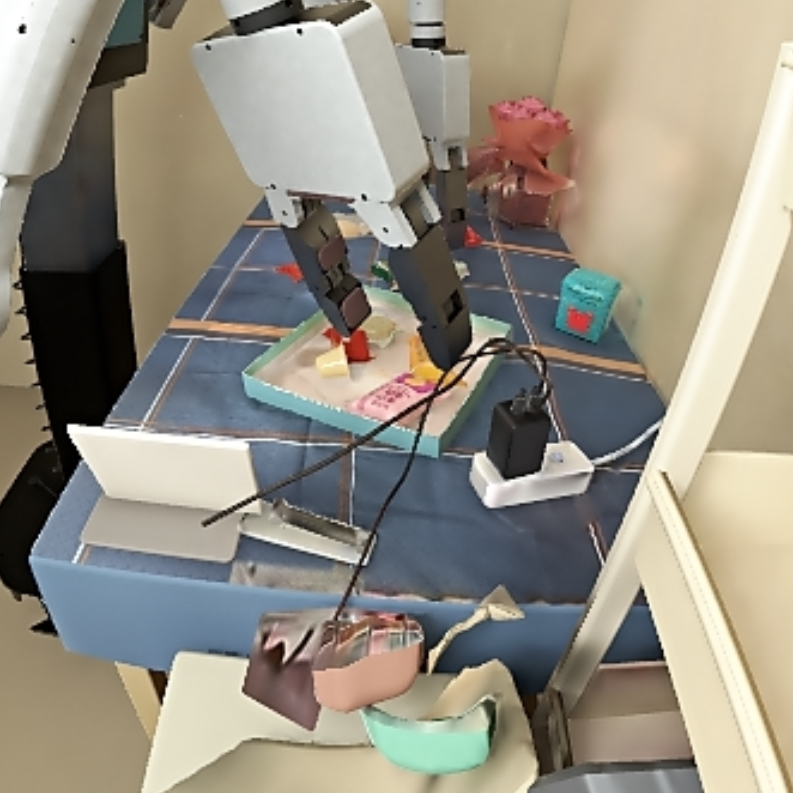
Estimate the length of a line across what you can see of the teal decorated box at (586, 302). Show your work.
Real size ≈ 10.2 cm
Edges: (574, 335), (598, 271)
Size in the image = sqrt((598 - 574)^2 + (335 - 271)^2) = 68 px
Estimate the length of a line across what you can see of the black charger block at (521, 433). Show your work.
Real size ≈ 5.2 cm
Edges: (491, 429), (548, 437)
Size in the image = sqrt((548 - 491)^2 + (437 - 429)^2) = 58 px
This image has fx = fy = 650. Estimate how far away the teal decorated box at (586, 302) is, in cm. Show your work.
Depth = focal length * real size / size in the image = 650 * 10.2 / 68 = 97.5 cm
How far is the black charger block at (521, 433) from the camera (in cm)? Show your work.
Depth = focal length * real size / size in the image = 650 * 5.2 / 58 = 58.3 cm
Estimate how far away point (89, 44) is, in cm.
25.5
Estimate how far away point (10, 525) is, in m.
1.07
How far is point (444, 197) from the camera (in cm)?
84.4
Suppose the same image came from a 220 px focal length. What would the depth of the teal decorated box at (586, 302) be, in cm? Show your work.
Depth = focal length * real size / size in the image = 220 * 10.2 / 68 = 33.0 cm
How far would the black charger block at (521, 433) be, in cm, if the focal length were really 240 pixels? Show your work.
Depth = focal length * real size / size in the image = 240 * 5.2 / 58 = 21.5 cm
